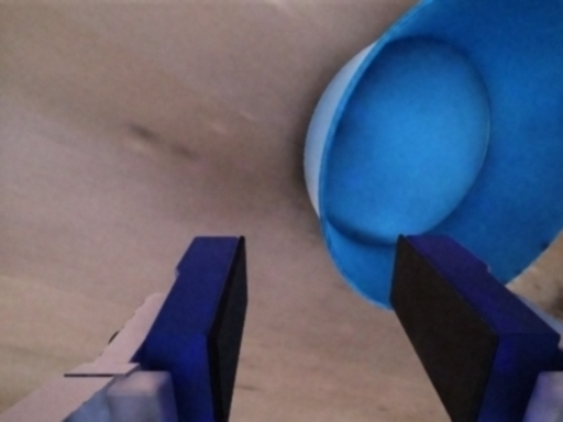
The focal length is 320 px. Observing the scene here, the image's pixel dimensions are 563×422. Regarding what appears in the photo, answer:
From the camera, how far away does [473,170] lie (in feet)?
0.535

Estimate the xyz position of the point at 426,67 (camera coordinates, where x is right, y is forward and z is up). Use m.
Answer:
(0.062, 0.136, 0.062)

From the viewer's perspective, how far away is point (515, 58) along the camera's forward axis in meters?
0.126

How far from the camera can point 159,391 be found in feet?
0.129

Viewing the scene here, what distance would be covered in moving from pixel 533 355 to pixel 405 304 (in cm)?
2.8

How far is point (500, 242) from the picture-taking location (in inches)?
5.74

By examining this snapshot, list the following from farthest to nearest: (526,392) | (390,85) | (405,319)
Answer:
(390,85) → (405,319) → (526,392)

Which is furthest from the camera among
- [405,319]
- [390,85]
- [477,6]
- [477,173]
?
[477,173]

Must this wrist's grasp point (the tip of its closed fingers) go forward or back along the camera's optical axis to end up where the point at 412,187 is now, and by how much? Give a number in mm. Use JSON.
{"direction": "forward", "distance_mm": 79}

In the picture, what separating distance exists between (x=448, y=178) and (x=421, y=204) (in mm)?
19

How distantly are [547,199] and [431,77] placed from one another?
73 mm

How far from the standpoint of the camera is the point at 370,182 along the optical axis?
5.86 inches

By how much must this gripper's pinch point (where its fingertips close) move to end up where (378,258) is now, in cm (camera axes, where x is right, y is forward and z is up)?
(3.7, 7.3, -0.9)

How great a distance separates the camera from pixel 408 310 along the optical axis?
0.221 ft

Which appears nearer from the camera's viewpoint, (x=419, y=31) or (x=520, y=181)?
(x=419, y=31)

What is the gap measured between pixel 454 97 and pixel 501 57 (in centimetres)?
2.2

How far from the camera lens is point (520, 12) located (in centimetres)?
10.6

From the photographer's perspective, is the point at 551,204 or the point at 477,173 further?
the point at 477,173

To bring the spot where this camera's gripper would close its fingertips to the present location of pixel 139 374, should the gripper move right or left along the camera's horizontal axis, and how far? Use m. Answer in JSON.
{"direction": "left", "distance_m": 0.028}

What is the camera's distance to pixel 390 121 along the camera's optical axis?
0.462 ft

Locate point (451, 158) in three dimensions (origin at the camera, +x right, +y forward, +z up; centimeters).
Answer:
(8.4, 15.7, 2.6)

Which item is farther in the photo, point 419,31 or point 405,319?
point 419,31

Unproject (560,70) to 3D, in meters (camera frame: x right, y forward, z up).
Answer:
(0.105, 0.119, 0.053)

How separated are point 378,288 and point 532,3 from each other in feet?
0.359

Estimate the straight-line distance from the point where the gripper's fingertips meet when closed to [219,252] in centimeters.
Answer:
2.6

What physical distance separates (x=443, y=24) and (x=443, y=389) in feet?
0.402

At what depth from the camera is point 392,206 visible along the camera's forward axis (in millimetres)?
157
